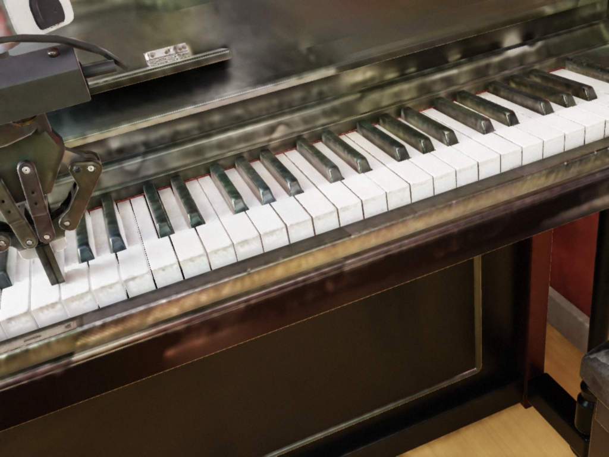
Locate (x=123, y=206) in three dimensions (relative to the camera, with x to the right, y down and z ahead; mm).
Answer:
(-177, -21, 623)

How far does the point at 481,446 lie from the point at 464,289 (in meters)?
0.335

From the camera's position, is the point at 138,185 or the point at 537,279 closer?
the point at 138,185

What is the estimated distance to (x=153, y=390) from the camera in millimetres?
948

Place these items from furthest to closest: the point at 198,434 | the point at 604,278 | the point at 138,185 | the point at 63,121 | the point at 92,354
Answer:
1. the point at 198,434
2. the point at 604,278
3. the point at 138,185
4. the point at 63,121
5. the point at 92,354

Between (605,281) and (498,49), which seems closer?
(498,49)

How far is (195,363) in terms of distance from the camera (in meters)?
0.953

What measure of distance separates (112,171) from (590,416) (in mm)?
883

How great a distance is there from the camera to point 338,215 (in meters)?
0.558

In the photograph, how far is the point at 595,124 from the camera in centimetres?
61.3

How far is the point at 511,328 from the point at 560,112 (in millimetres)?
623

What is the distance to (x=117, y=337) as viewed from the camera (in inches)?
19.86

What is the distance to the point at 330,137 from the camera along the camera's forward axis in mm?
659

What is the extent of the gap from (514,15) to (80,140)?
476 millimetres

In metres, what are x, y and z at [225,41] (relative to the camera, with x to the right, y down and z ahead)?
(-0.079, -0.188, 0.640)

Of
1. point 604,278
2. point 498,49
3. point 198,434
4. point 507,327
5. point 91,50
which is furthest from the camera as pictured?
point 507,327

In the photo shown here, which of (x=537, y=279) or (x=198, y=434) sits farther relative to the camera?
(x=537, y=279)

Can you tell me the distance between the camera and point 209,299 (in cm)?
52.1

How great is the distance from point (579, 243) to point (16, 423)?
111.1 cm

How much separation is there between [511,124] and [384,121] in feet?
0.428

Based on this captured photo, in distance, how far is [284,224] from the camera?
54.0cm

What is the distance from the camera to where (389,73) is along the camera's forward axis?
0.686 meters

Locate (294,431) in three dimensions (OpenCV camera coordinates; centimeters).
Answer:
(-1.7, 35.0, 109.7)
